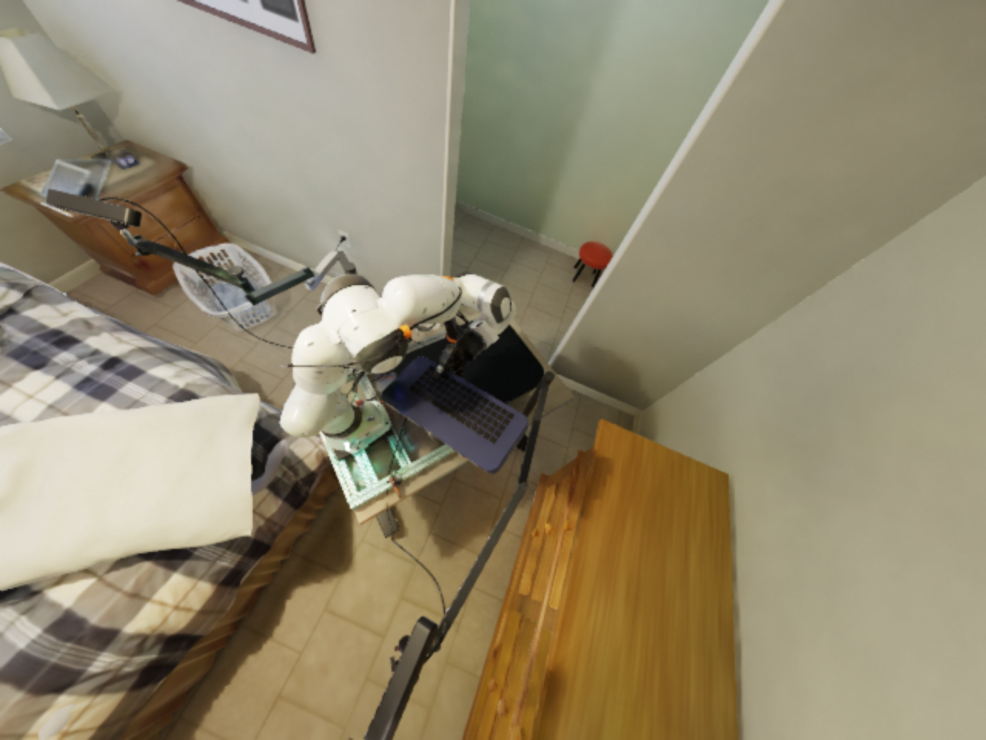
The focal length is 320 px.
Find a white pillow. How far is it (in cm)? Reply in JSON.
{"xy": [167, 463], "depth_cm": 98.0}
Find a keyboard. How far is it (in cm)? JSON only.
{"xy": [461, 424], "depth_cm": 79.7}
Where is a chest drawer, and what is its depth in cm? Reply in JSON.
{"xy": [555, 526], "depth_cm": 135.7}
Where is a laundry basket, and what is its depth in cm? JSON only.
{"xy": [204, 309], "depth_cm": 187.4}
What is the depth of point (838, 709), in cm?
70.5
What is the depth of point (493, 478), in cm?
191.4
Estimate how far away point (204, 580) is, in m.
1.04
